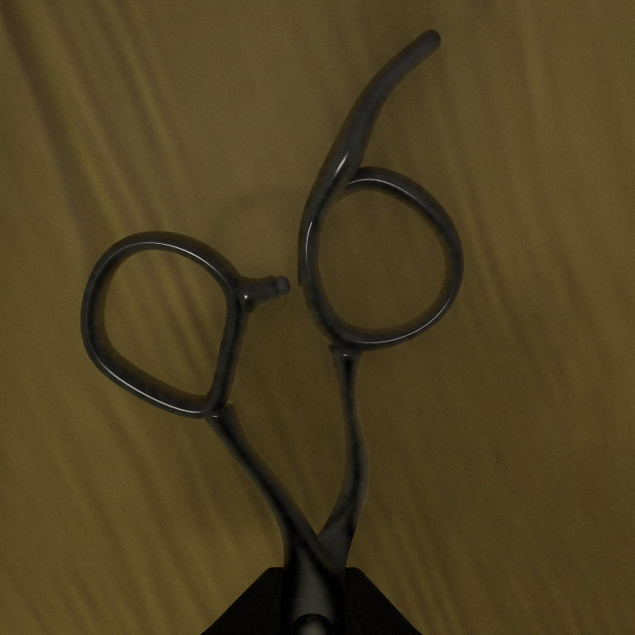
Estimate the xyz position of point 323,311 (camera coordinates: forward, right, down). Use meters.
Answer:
(0.081, 0.001, -0.001)

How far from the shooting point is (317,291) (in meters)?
0.080

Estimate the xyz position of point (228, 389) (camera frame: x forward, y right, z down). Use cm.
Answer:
(8.5, -1.4, 1.1)

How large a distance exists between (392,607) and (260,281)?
5.1 centimetres

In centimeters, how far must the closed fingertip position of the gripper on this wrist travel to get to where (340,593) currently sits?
1.1

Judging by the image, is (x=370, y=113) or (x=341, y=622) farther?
(x=341, y=622)

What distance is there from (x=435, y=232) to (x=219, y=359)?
1.45 inches

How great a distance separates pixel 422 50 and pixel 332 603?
0.088 m

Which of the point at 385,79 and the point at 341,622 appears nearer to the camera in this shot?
the point at 385,79

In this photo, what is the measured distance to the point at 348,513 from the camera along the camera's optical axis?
0.090 metres

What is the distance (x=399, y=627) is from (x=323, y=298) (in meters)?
0.045

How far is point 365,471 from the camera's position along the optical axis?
0.088 metres

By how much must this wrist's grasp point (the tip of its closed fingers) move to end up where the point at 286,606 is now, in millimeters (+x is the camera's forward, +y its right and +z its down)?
(-9, -5, -3)

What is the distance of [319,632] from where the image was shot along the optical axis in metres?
0.095

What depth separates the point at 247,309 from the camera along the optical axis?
0.263 feet

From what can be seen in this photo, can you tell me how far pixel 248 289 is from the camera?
7.9 cm

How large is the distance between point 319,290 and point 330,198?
0.044 feet

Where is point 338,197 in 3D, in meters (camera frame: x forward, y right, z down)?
(0.076, 0.003, -0.017)

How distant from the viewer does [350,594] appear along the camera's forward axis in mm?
85

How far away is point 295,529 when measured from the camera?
0.091m

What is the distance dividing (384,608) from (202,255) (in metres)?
0.056

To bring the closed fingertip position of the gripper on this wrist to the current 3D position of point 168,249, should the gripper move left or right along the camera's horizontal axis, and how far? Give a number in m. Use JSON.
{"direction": "left", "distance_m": 0.020}

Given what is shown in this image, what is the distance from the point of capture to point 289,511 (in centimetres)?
9.0
